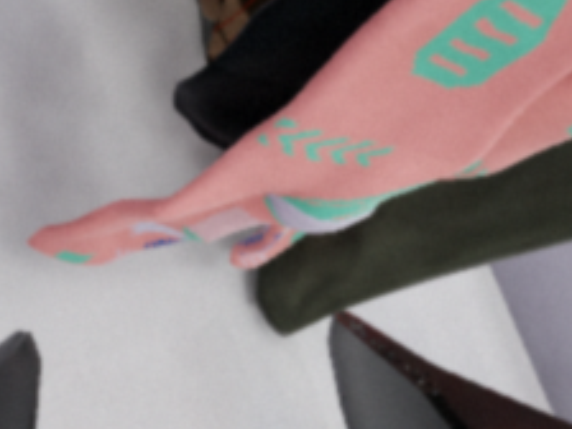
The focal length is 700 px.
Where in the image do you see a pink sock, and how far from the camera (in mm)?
(376, 146), 298 mm

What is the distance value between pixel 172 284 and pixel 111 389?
0.098 metres

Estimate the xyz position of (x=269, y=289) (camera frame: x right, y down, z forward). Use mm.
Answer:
(-18, 61, 586)

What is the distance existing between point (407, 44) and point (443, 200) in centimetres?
27.7

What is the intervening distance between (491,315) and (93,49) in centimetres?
54.3

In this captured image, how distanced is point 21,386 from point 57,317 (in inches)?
14.46

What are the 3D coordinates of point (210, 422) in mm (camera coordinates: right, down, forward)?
(-61, 157, 540)

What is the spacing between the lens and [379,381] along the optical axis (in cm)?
11.4

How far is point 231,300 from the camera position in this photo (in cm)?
58.9

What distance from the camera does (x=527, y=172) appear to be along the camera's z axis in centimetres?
48.6

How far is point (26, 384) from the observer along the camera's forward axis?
129mm

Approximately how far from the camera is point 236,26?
0.407m

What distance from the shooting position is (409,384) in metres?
0.100

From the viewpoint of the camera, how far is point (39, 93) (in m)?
0.512

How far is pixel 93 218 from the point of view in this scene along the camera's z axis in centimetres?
37.6
